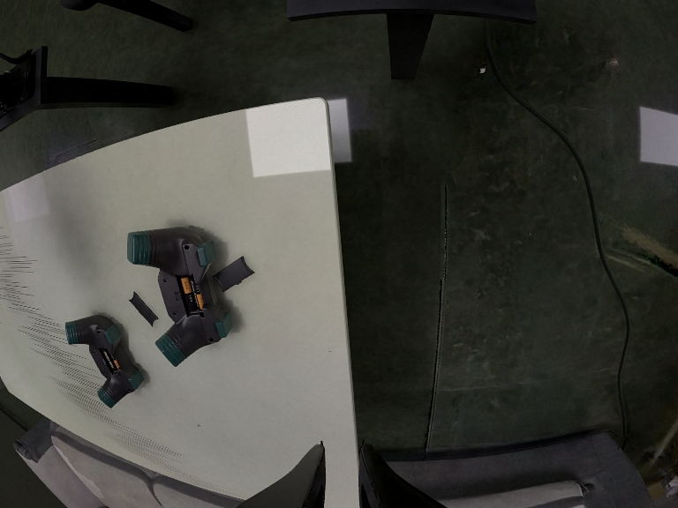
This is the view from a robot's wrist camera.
(1) What's the distance between the spot at pixel (282, 141) and the black cable located at (555, 130), in centimetres?
Solution: About 66.5 centimeters, straight-line.
(2) Guess how far the black cable located at (555, 130) is from the lens. (in centimetres)
Solution: It's 60.9 centimeters away.
(3) How far is the spot at pixel (135, 446) from where the picture was taken, in centimetres?
Solution: It's about 55.9 centimeters away.
(4) how far behind the spot at pixel (282, 141), depth-wise, is the u-shaped gadget located at (114, 387), in centimetres?
Solution: The u-shaped gadget located at (114, 387) is 12.0 centimeters farther back.
(5) What's the depth of the dark grey battery cover located at (150, 319) in this frame, in centimetres?
Solution: 39.3 centimeters.
(6) Let me know the depth of the spot at pixel (262, 186). (in centimetres)
Solution: I'd say 30.7 centimeters.
(7) is the camera less than 21 centimeters away from the spot at pixel (65, 315)
Write 1 for yes and 0 for no.
Solution: 0
(8) Which is further into the scene, the spot at pixel (415, 492) or the spot at pixel (304, 431)?
Solution: The spot at pixel (304, 431) lies farther out.
